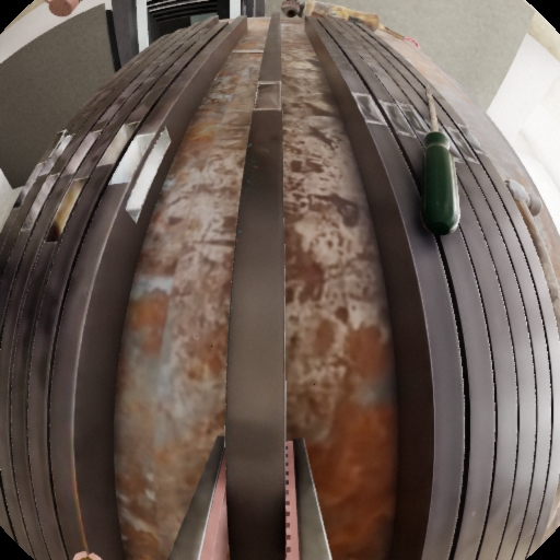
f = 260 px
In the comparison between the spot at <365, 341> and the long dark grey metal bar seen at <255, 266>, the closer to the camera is the long dark grey metal bar seen at <255, 266>.
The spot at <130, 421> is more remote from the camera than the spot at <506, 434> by 36 millimeters.
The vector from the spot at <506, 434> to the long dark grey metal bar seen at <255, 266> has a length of 150 millimeters.
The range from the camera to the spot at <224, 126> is 204 millimeters.
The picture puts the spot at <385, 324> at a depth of 138 millimeters.
